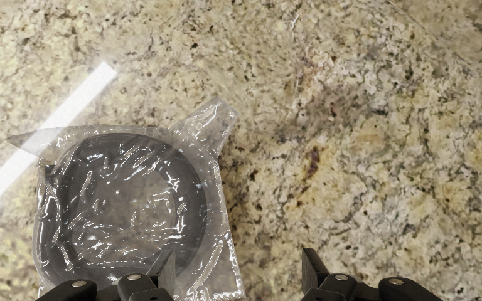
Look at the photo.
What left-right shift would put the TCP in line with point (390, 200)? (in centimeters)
13.4 cm right
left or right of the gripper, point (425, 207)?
right
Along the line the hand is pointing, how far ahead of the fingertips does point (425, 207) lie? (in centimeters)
13.4 cm
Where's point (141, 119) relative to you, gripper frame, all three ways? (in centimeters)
9.0 cm left, 8.2 cm up, 14.8 cm forward
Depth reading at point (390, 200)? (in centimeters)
32.2 cm
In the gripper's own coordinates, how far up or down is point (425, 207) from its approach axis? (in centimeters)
0.4 cm up
